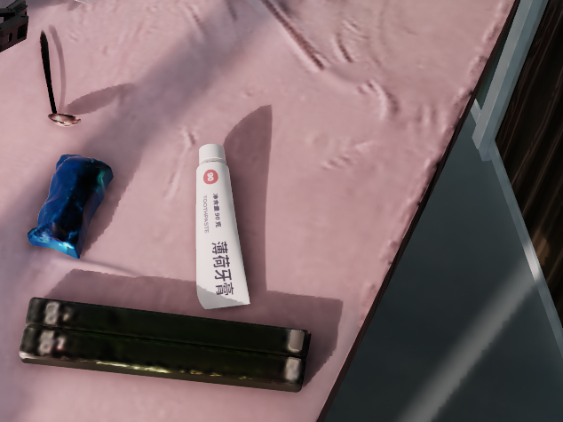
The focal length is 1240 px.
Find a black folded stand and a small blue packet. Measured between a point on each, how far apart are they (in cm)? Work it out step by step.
Black folded stand: at (71, 346), depth ≈ 117.2 cm
Small blue packet: at (74, 209), depth ≈ 124.1 cm
Offset in the image plane ≈ 13.0 cm
Depth offset = 124.1 - 117.2 = 6.9 cm
Distance = √(offset in the image plane² + depth offset²) = √(13.0² + 6.9²) = 14.7 cm
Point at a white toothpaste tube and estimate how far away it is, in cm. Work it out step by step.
Position in the image: (216, 195)
Edges: (202, 164), (225, 307)
Span in the image = √((225 - 202)² + (307 - 164)²) = 145 px
Real span ≈ 15.4 cm
Depth = focal length × real span / span in the image = 1240 × 15.4 / 145 = 131.7 cm
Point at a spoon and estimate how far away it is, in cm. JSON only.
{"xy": [63, 121], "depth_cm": 132.7}
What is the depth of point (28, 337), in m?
1.18
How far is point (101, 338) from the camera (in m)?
1.18
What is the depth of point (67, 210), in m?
1.24
